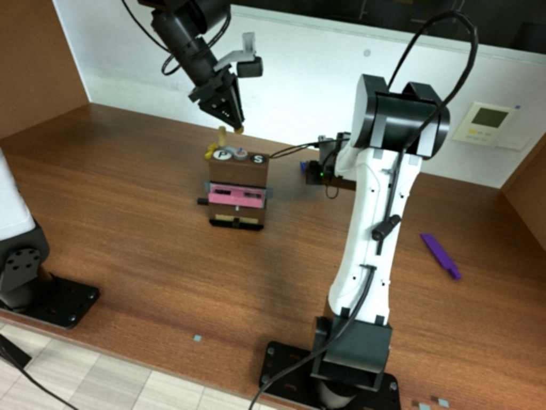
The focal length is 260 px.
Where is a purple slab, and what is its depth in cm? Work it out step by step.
Position in the image: (426, 238)
Endpoints: (424, 233), (459, 279)
Size in pixels = √((459 - 424)² + (279 - 233)²) = 58 px
Physical size ≈ 14.0 cm
Depth = focal length · physical size / size in pixels = 260 · 14.0 / 58 = 62.8 cm
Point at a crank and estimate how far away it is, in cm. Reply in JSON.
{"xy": [222, 130], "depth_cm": 54.5}
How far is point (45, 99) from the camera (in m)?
0.911
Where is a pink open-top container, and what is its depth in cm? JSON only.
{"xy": [233, 199], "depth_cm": 55.4}
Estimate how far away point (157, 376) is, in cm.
101.8
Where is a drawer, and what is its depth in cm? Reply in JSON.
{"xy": [234, 219], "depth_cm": 62.8}
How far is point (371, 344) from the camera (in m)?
0.291
